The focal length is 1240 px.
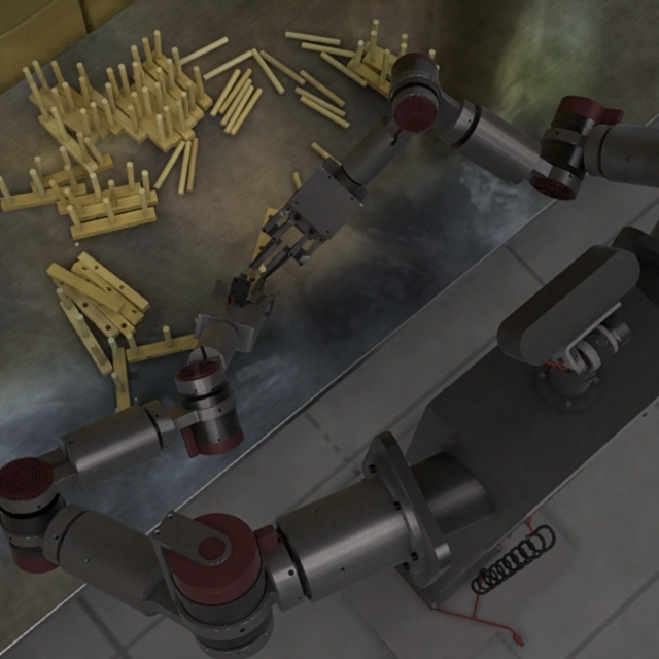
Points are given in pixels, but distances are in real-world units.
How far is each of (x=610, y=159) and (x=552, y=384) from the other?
48.5 centimetres

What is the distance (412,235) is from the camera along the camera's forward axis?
1.998 m

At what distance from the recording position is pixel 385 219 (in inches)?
78.94

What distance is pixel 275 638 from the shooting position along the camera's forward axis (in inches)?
98.96

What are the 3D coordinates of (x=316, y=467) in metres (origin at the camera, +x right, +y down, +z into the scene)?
(-0.027, 0.294, 2.626)

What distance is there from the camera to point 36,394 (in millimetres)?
1895

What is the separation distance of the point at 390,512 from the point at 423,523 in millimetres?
47

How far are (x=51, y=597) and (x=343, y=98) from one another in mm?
927

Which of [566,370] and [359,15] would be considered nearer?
[566,370]

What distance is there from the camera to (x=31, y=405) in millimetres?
1890

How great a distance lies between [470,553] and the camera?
193.9 cm

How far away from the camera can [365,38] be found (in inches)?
82.97

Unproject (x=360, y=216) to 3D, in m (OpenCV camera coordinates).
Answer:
(0.051, -0.183, 2.005)

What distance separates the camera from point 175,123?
2.029 m

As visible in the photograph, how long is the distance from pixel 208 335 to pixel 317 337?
1.090 feet

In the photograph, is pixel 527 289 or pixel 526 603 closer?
pixel 526 603

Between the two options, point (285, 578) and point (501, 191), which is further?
point (501, 191)
